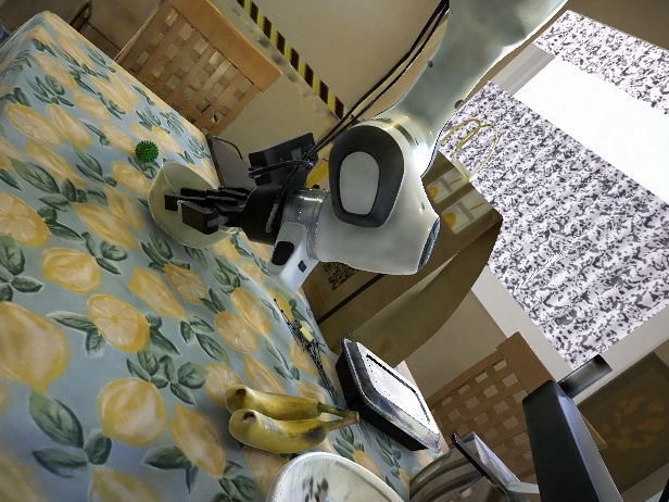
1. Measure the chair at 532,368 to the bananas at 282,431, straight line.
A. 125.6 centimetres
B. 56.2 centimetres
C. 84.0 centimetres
A.
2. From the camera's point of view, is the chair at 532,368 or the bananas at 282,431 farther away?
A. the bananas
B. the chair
B.
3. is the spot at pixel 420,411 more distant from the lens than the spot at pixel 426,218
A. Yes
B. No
A.
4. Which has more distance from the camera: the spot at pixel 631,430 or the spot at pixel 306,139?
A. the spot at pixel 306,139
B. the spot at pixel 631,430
B.
